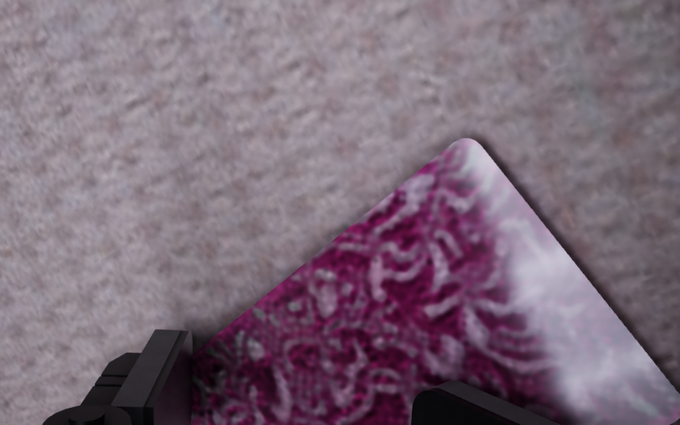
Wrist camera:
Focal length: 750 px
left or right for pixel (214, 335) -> Left
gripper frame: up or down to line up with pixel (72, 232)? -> Up
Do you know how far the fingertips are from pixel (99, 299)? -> About 5.0 centimeters
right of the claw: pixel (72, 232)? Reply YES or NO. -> NO
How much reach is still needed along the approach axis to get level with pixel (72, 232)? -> About 2.1 centimeters
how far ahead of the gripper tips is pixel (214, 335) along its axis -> About 0.7 centimeters
